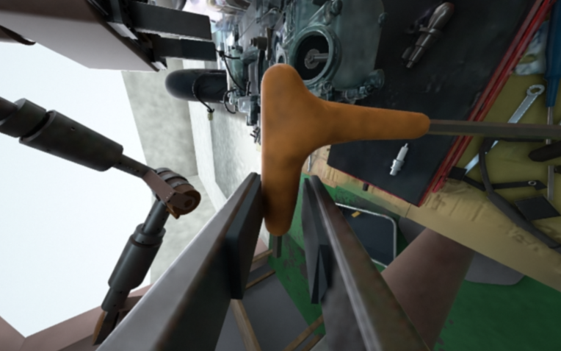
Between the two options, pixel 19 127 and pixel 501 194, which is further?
pixel 501 194

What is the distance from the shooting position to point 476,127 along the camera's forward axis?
0.06m

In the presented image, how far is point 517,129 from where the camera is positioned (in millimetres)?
61

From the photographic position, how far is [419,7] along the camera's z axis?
0.858ft

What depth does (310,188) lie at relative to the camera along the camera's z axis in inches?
2.58

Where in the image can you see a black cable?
[209,113]

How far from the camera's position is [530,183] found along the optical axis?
28.5 cm

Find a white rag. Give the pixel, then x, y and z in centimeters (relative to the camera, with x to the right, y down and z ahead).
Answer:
(527, 62), at (40.8, -18.6, 27.3)

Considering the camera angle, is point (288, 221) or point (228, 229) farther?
point (288, 221)

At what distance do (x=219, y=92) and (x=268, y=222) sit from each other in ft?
1.58

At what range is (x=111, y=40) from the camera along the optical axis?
17.0cm

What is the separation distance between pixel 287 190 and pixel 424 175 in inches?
13.41

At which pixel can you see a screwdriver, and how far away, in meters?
(545, 154), 0.265 meters

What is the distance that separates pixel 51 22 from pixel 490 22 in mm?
474

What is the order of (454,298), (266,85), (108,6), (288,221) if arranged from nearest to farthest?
(266,85), (288,221), (108,6), (454,298)

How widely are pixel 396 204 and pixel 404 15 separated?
0.42 m

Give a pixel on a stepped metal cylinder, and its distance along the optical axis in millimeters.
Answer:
[429, 35], 240 millimeters

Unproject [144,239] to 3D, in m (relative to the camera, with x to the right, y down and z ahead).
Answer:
(-0.302, 0.141, 0.365)

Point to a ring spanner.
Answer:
[519,113]

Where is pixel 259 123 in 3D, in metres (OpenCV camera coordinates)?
(-0.051, -0.127, 0.399)

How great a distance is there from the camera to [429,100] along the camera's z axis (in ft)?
0.89

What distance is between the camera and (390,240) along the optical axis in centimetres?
115.3
